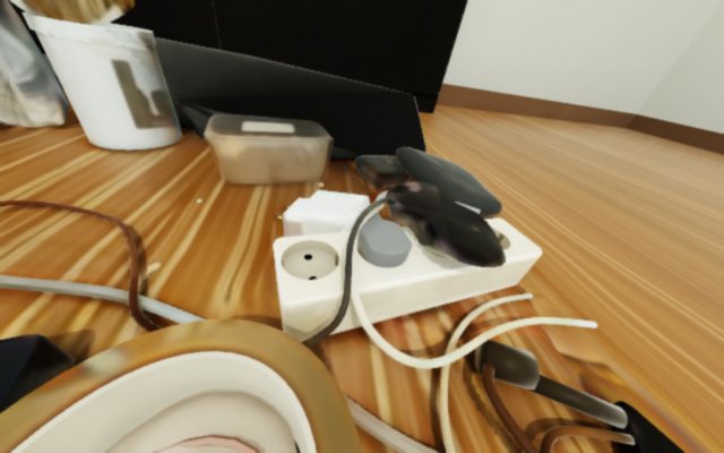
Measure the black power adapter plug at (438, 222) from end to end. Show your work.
Real size ≈ 8.7 cm
Edge pixels: (388, 191), (503, 263)
Apparent size = √((503 − 388)² + (263 − 191)²) = 136 px
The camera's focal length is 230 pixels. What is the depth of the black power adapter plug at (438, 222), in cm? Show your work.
Distance from the camera = focal length × real size ÷ apparent size = 230 × 8.7 ÷ 136 = 14.7 cm
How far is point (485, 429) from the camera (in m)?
0.118
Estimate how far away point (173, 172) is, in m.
0.264
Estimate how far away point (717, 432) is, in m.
0.133
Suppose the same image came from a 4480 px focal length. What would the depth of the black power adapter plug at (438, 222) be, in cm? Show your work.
Distance from the camera = focal length × real size ÷ apparent size = 4480 × 8.7 ÷ 136 = 286.6 cm
